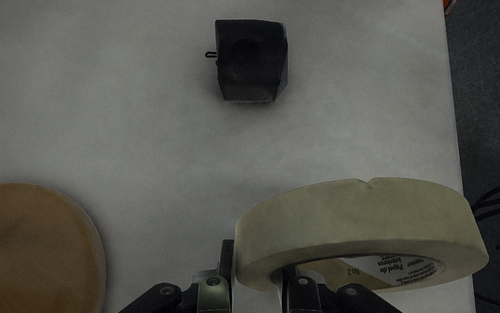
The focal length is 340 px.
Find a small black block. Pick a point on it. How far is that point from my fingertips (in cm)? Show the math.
Where the fingertips would meet: pixel (257, 256), depth ~ 18.6 cm
Small black block: pixel (237, 60), depth ~ 25.8 cm
Ahead = object depth - fingertip depth = 25.8 - 18.6 = 7.2 cm
Right of the fingertips ~ -1.3 cm
Down from the fingertips ~ -12.7 cm
Distance = sqrt(ahead**2 + right**2 + down**2) = sqrt(7.2**2 + (-1.3)**2 + (-12.7)**2) = 14.7 cm
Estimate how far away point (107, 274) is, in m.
0.234
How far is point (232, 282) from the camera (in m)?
0.153
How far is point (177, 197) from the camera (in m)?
0.259
